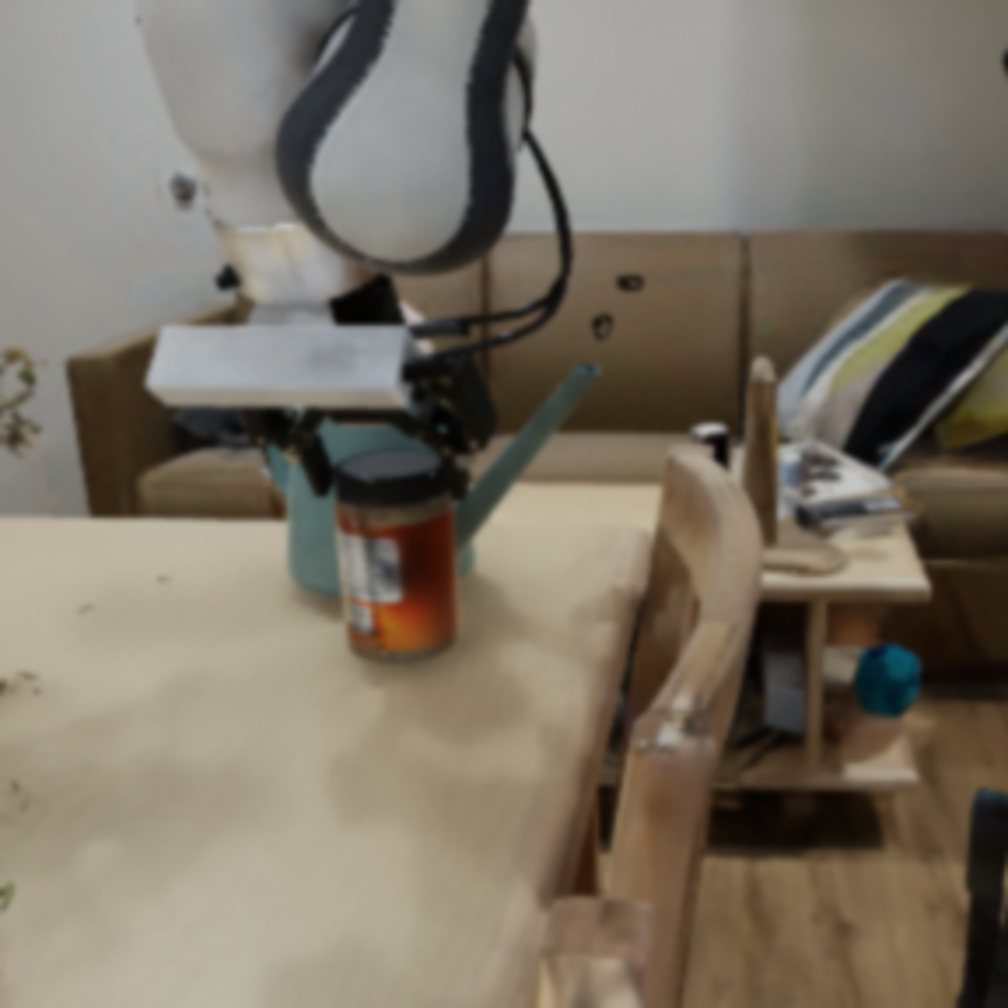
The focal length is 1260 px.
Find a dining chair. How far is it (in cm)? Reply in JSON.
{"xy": [722, 610], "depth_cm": 60.7}
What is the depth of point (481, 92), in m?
0.494
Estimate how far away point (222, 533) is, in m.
1.077
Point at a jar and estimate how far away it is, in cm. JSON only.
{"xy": [418, 561], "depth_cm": 79.6}
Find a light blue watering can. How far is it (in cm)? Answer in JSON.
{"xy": [512, 467], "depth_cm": 85.3}
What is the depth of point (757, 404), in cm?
190.3
